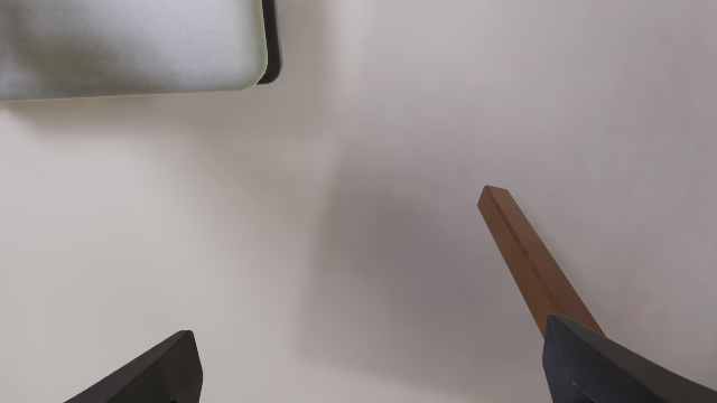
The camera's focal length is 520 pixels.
camera-to-spot at 621,400 distance ... 80 mm
camera range to the spot at 597,344 ... 91 mm
the spot at 239,46 distance to camera ... 592 mm
camera-nearest of the spot at 229,68 and the spot at 514,215 ... the spot at 229,68
the spot at 47,3 camera range ... 568 mm
